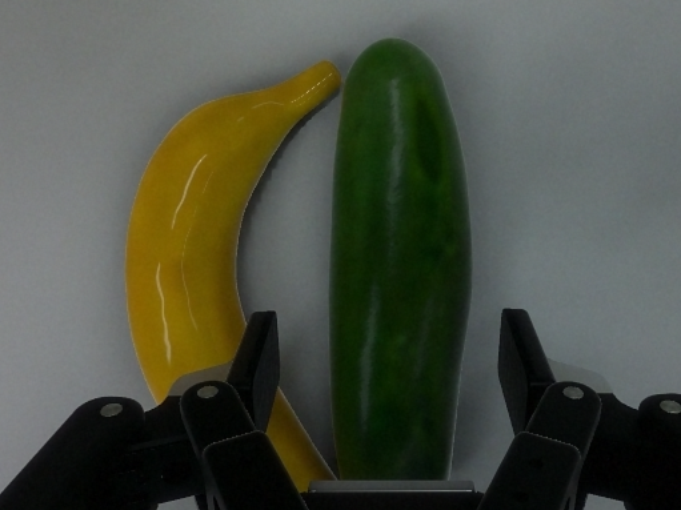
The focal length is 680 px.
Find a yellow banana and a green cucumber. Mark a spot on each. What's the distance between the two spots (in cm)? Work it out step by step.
Yellow banana: pixel (205, 328), depth: about 22.1 cm
Green cucumber: pixel (388, 244), depth: about 20.6 cm
Difference across the image: about 6.5 cm
Depth difference = 22.1 - 20.6 = 1.5 cm
Straight-line distance = sqrt(difference across the image^2 + depth difference^2) = sqrt(6.5^2 + 1.5^2) = 6.7 cm
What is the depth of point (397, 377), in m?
0.22
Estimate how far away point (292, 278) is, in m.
0.25
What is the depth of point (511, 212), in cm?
24.3
